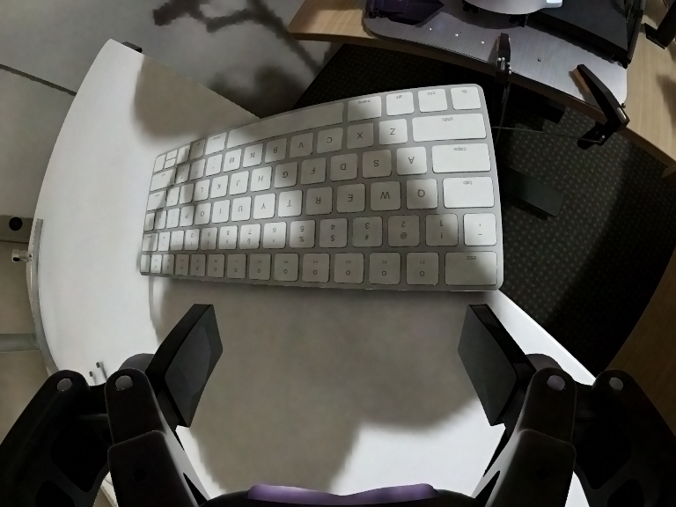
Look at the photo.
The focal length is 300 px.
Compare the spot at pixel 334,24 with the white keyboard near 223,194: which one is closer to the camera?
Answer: white keyboard near 223,194
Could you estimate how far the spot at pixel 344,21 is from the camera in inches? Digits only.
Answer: 15.5
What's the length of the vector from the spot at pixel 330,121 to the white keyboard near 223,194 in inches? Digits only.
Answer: 3.5
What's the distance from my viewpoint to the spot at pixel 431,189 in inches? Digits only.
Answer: 5.6
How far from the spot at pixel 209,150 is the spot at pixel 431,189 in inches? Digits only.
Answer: 6.6
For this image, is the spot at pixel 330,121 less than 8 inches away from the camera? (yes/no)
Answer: yes
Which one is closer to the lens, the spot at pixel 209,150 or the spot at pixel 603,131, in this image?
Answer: spot at pixel 209,150
